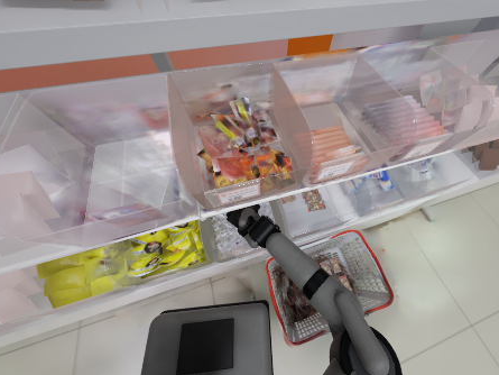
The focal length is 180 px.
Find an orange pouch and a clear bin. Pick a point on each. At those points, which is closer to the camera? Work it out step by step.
Orange pouch: at (264, 158), depth: about 43.9 cm
Clear bin: at (434, 82), depth: about 54.3 cm
Compare the depths: 43.9 < 54.3
Closer to the camera: orange pouch
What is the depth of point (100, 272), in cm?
54.0
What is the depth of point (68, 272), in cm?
53.2
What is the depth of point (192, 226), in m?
0.58
